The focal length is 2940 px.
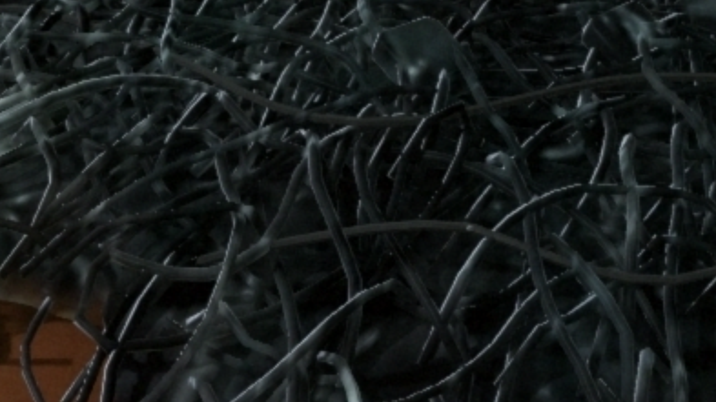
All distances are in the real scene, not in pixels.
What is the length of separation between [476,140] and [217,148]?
2.9 centimetres

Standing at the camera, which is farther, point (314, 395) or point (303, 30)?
point (303, 30)

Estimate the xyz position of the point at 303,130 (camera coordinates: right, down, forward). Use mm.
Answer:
(-6, -8, 328)

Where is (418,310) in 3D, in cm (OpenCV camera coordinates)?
(0.6, 1.2, 31.4)

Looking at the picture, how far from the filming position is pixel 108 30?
346 mm

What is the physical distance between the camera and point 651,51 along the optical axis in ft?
1.127

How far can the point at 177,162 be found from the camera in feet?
1.062

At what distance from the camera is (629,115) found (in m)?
0.344

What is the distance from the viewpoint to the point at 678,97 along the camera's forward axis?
0.338m

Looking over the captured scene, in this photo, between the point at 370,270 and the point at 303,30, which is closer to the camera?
the point at 370,270

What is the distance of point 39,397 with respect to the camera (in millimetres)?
315

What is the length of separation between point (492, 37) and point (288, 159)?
0.038 meters

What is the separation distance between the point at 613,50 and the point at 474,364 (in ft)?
0.183

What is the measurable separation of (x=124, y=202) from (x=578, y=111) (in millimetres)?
53

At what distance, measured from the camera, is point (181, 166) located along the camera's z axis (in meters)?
0.324

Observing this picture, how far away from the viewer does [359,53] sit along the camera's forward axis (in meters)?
0.341

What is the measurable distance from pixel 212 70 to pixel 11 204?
0.104 ft

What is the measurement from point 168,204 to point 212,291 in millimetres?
12

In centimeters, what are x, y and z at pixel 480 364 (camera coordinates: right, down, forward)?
(1.3, 1.7, 30.5)

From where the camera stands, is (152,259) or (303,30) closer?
(152,259)

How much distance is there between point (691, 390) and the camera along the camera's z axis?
30.9 cm
